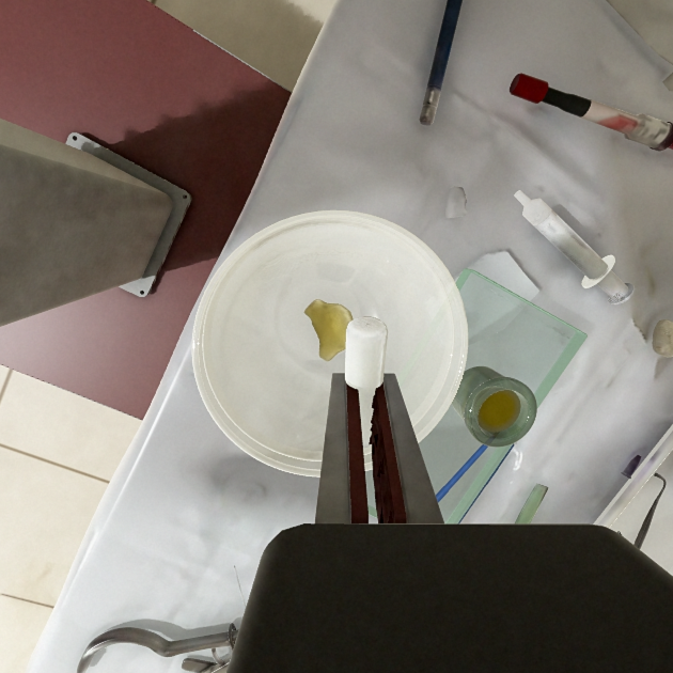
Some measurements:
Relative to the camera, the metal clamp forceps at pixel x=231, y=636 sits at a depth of 0.25 m.
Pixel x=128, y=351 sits 0.67 m from the camera.
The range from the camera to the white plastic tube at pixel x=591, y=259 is 0.22 m.
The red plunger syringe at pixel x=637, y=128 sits 0.20 m from the camera.
